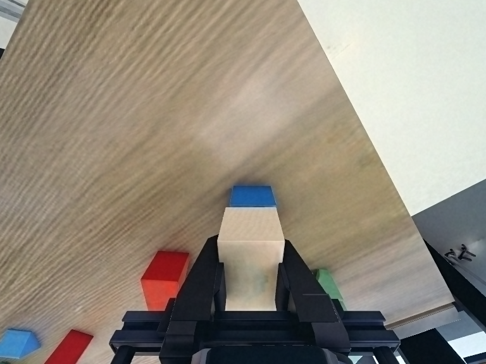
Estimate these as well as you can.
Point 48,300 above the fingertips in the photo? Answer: no
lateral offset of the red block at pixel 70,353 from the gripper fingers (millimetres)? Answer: left by 210 millimetres
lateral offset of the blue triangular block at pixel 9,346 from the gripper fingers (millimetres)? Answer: left by 299 millimetres
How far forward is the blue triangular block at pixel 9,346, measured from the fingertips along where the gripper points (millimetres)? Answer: 32 millimetres
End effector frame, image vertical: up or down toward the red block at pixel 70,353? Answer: down
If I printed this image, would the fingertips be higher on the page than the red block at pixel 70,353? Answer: yes
